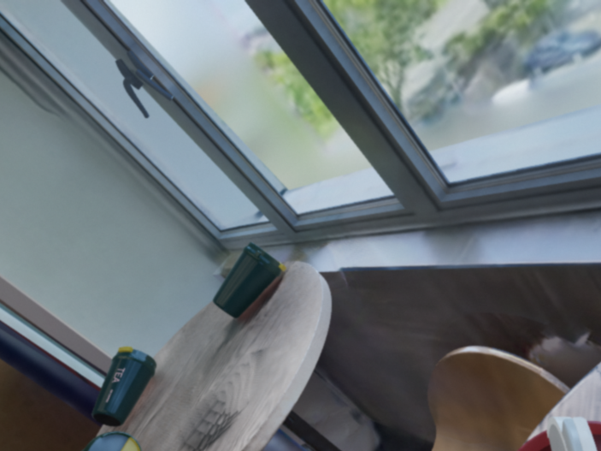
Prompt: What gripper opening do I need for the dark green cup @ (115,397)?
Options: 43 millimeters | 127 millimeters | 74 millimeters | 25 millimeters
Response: 74 millimeters

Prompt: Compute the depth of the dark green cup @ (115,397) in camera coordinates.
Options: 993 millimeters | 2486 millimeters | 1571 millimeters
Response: 993 millimeters

